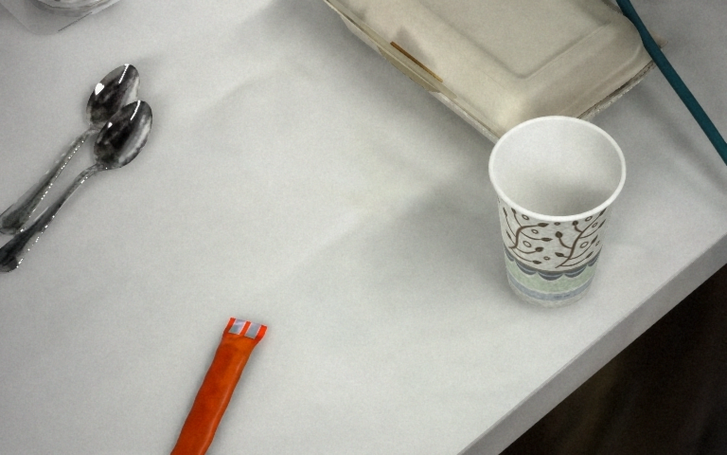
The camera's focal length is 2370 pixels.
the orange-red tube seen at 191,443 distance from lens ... 153cm
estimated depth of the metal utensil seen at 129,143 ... 170cm
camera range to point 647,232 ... 165cm
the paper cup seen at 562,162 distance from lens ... 159cm
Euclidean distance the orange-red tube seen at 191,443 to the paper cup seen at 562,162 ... 31cm
